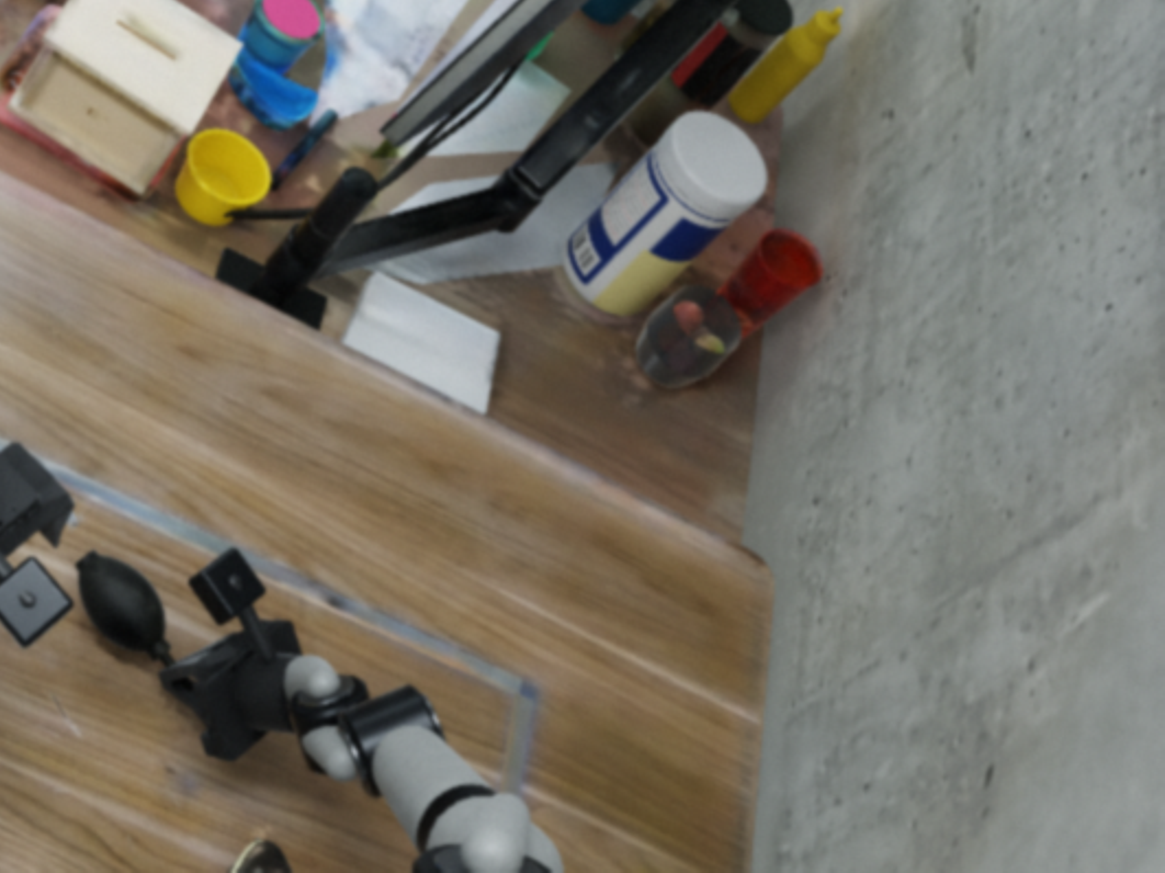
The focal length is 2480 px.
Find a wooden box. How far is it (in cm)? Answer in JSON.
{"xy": [134, 112], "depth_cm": 216.4}
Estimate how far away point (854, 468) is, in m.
2.268
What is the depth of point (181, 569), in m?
1.988
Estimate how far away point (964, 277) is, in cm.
225.1
